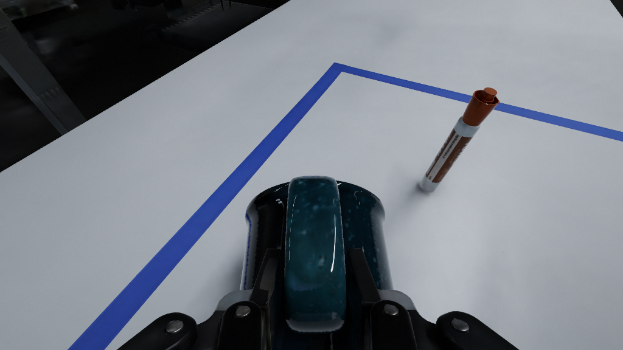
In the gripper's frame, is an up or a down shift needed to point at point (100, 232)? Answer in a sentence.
In the gripper's own frame, pointing straight at point (100, 232) requires the gripper to move down.
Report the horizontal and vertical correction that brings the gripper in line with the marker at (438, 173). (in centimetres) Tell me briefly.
12.3 cm to the right and 1.3 cm up, roughly.
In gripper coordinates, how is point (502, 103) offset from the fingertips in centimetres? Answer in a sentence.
Shift 28.2 cm to the right, 8.3 cm up and 29.3 cm forward.
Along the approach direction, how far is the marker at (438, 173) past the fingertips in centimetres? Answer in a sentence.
It's 13.9 cm.
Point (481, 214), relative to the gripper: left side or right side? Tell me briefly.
Point (481, 214)? right.
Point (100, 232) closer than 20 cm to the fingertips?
no
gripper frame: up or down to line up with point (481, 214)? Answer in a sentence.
For pointing at point (481, 214), the required vertical shift in the tool frame is down.
